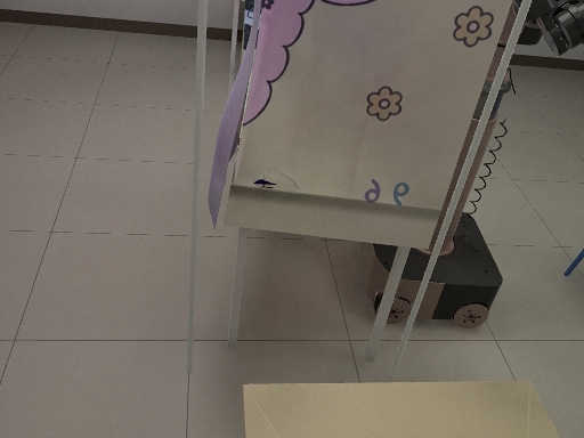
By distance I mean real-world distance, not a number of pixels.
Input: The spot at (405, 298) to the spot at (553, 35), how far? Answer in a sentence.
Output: The segment joining the spot at (405, 298) and the spot at (553, 35) has a length of 3.7 ft.
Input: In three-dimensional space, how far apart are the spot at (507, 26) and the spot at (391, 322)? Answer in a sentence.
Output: The actual distance between the spot at (507, 26) and the spot at (391, 322) is close to 3.8 ft.
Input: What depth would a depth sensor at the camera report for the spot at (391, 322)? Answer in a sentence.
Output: Along the camera's viewing axis, the spot at (391, 322) is 7.6 ft out.
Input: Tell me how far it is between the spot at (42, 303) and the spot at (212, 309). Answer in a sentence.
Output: From the spot at (42, 303) to the spot at (212, 309) it is 2.1 ft.
